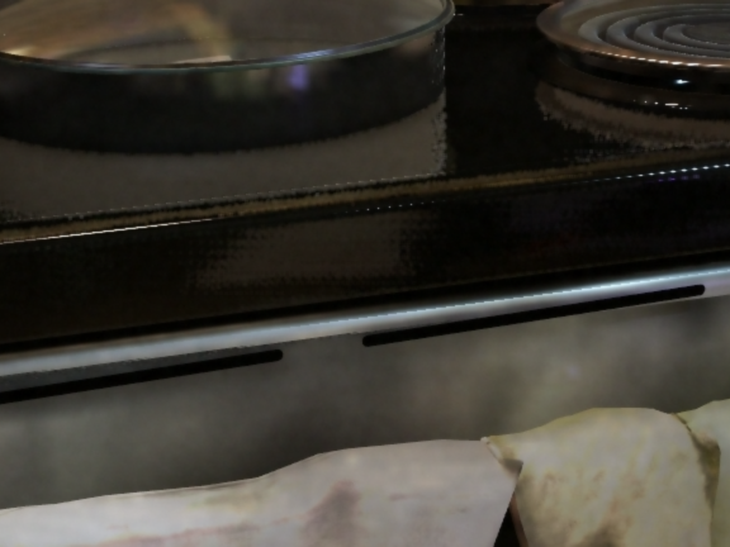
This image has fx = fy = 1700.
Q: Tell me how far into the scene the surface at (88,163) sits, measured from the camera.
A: roughly 23.6 inches
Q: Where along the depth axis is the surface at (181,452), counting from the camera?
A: roughly 21.2 inches
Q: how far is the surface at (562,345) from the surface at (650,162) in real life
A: roughly 2.6 inches
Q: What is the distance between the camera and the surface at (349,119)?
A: roughly 24.6 inches
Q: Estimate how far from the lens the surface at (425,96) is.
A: roughly 25.9 inches
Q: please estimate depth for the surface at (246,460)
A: roughly 21.5 inches
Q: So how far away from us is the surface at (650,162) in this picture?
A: roughly 22.2 inches
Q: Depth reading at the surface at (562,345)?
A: roughly 22.3 inches
